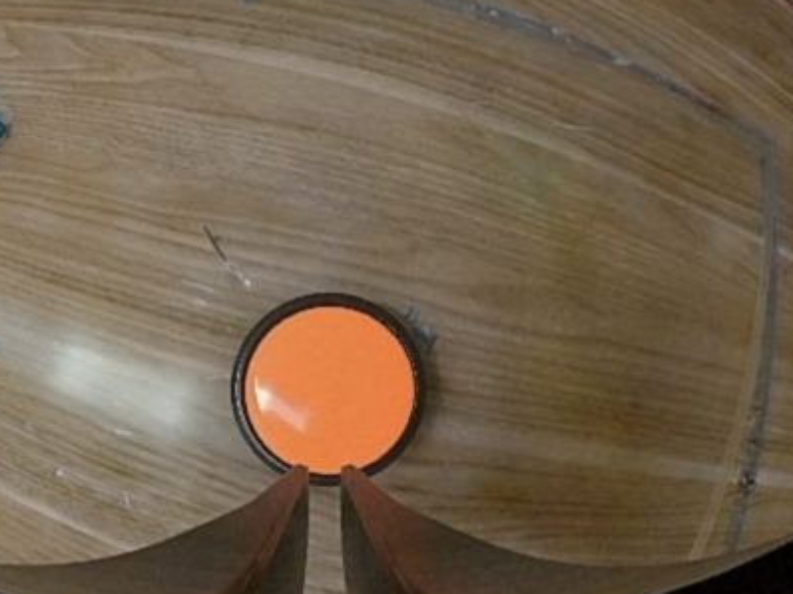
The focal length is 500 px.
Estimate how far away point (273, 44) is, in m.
0.277
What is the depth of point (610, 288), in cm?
25.7
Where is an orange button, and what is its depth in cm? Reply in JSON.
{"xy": [345, 379], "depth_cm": 20.4}
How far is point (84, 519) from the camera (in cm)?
21.8
